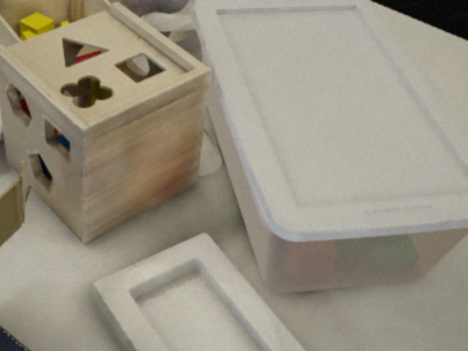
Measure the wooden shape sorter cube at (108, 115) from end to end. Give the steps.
Physical size ≈ 19.4 cm
Endpoints: (74, 22), (144, 211)
Size in the image = √((144 − 74)² + (211 − 22)²) = 202 px
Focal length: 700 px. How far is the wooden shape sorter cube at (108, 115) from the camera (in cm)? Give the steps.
Distance = focal length × physical size ÷ size in the image = 700 × 19.4 ÷ 202 = 67.2 cm
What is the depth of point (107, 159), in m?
0.589
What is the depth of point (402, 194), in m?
0.554
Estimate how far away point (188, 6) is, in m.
0.869
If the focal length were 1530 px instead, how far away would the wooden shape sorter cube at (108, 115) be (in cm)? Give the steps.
Distance = focal length × physical size ÷ size in the image = 1530 × 19.4 ÷ 202 = 146.9 cm
